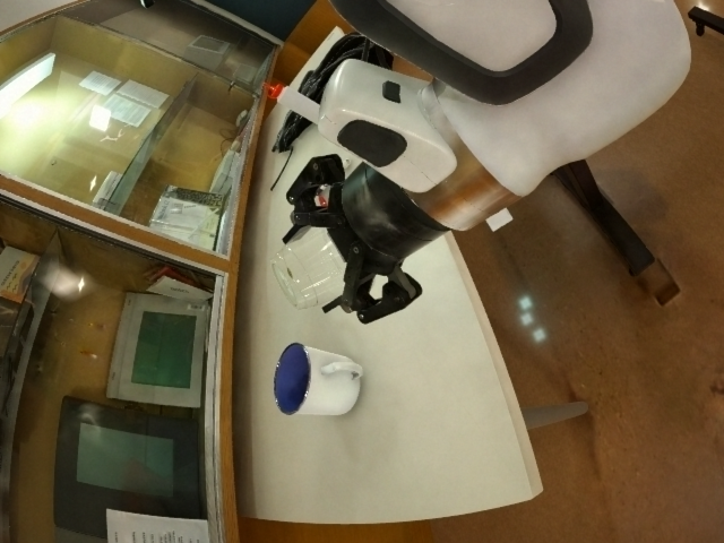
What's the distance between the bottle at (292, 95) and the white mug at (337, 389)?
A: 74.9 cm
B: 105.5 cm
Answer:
A
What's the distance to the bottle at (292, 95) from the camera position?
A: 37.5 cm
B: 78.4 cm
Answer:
B
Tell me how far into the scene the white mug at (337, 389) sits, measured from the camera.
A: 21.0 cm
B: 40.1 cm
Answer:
B
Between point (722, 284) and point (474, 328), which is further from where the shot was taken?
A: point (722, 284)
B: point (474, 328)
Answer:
A
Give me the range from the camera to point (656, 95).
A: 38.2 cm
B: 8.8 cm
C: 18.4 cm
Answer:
B
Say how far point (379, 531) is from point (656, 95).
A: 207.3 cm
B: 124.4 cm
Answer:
B
